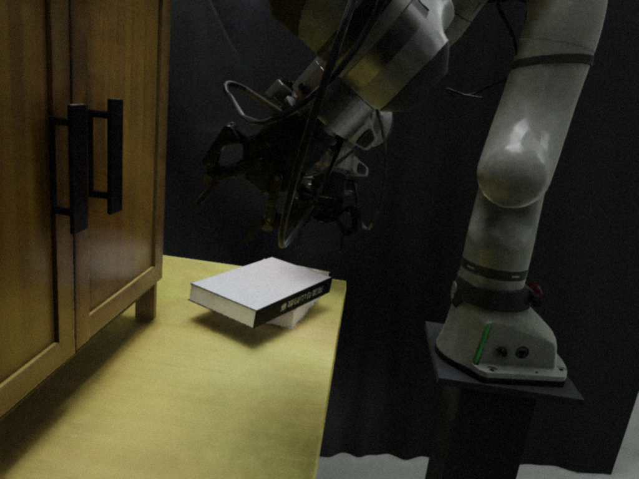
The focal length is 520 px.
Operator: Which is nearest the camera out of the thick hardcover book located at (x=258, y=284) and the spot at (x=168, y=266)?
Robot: Going with the thick hardcover book located at (x=258, y=284).
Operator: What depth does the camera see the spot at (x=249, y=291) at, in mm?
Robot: It's 926 mm away.
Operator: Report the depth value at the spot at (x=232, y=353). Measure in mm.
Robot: About 857 mm.
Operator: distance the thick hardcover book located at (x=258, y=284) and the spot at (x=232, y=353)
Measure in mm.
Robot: About 155 mm apart.
